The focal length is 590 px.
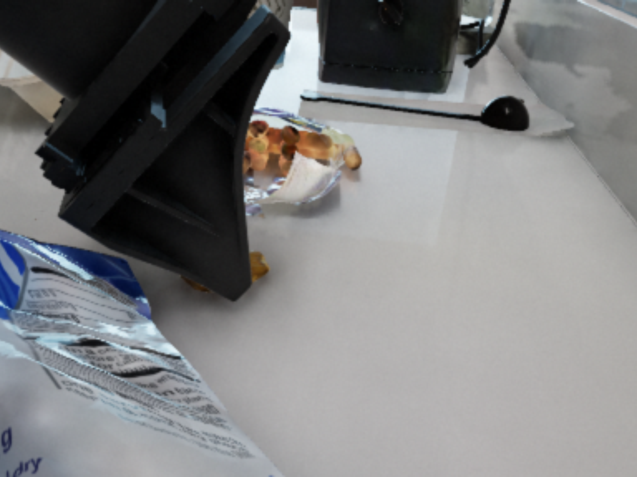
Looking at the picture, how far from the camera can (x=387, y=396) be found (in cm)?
22.2

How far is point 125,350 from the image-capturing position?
17.6 centimetres

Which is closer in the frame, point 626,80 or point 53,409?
point 53,409

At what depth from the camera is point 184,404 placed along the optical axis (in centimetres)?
16.3

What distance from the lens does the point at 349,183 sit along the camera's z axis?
391 mm

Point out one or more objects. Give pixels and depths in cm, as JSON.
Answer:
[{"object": "black scoop spoon", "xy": [498, 113], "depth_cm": 50.4}, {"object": "white napkin", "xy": [541, 116], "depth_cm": 53.1}]

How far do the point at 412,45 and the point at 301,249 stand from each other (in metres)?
0.340

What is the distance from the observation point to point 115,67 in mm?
193

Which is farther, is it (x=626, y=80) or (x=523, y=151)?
(x=523, y=151)

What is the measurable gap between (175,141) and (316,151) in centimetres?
20.3

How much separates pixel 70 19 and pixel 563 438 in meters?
0.222

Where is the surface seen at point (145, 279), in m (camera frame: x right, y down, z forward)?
(-0.082, 0.019, 0.278)

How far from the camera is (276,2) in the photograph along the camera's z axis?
0.593m

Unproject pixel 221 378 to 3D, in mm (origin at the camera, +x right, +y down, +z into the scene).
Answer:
(-37, 54, 224)

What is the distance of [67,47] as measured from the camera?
7.68 inches

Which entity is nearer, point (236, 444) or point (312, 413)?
point (236, 444)

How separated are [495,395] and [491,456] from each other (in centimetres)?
3.1

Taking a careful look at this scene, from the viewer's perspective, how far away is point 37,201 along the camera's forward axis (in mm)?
338
